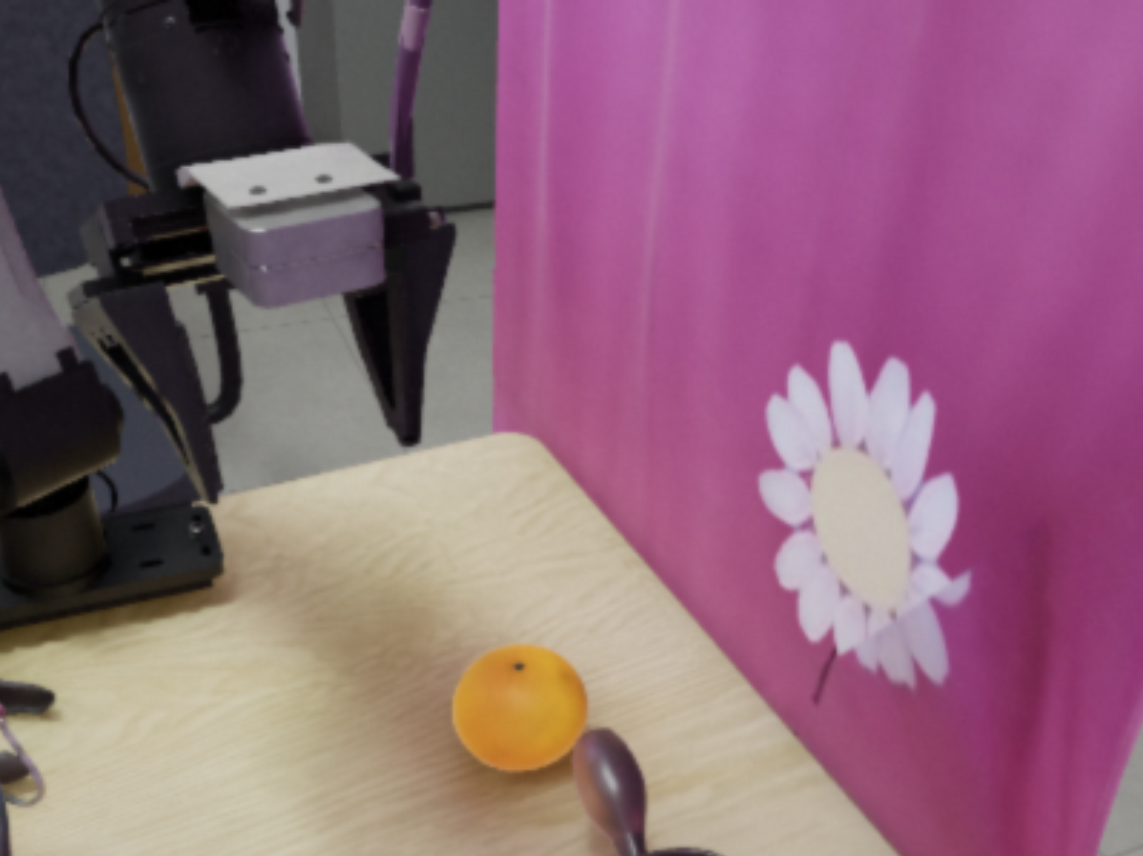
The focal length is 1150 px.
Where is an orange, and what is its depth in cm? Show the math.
Position in the image: (517, 725)
Edges: (452, 707), (587, 707)
Size in pixels = 587 − 452 = 135 px
True size ≈ 7.4 cm
Depth = focal length × true size / size in pixels = 1150 × 7.4 / 135 = 63.0 cm
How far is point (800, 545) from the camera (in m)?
0.626
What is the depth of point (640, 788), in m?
0.553
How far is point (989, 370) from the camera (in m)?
0.454
